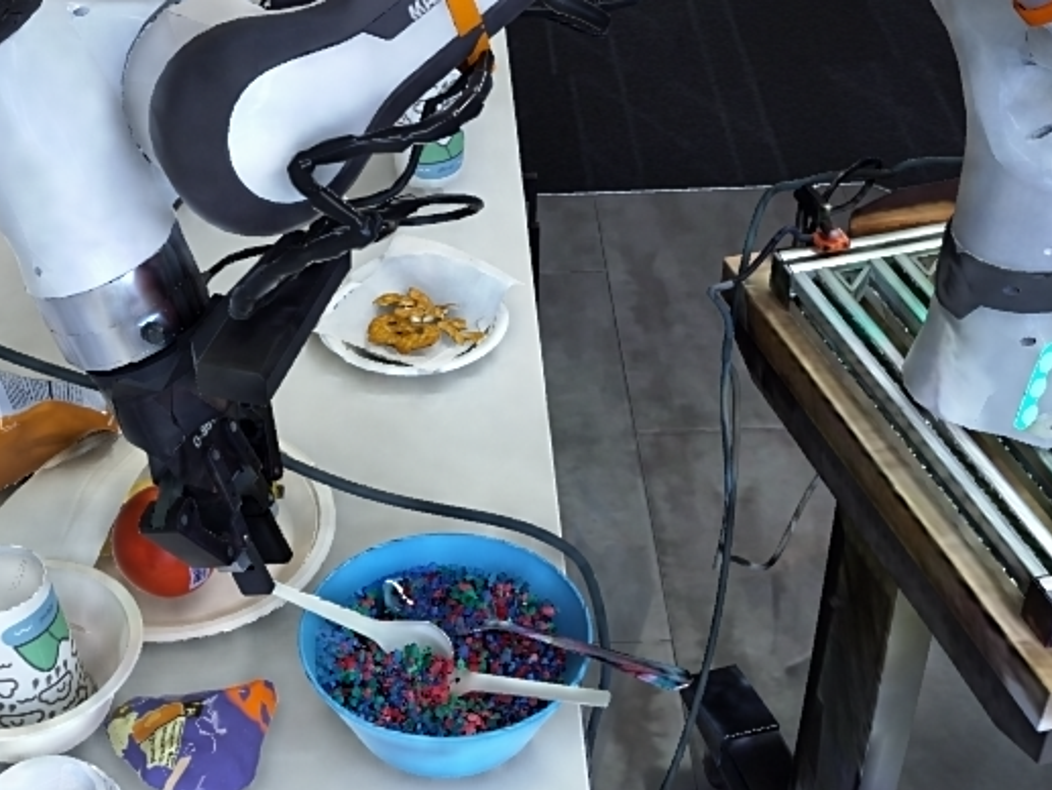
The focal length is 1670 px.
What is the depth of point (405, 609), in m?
1.03
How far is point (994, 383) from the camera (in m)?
1.31
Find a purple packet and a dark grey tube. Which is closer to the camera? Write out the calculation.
Purple packet: pixel (157, 729), depth ≈ 99.1 cm
Dark grey tube: pixel (599, 607), depth ≈ 118.4 cm
Compare the depths: 99.1 < 118.4
Closer: purple packet
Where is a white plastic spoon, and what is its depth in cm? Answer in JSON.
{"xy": [399, 632], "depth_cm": 101.0}
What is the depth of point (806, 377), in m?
1.49
